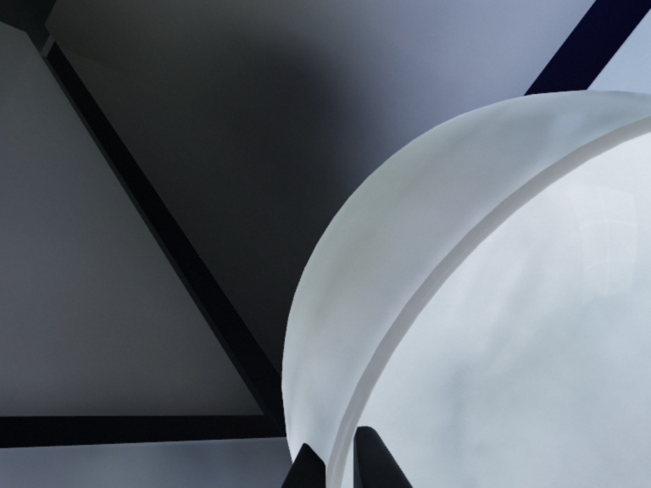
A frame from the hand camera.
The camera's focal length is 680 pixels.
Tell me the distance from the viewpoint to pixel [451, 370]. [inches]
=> 7.0 inches
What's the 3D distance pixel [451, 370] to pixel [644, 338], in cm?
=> 4.9 centimeters
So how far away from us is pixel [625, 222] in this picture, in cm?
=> 16.4 centimeters
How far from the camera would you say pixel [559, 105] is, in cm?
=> 10.7 centimeters
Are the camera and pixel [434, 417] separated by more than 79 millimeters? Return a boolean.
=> True
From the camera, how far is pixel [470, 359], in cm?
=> 17.9 centimeters
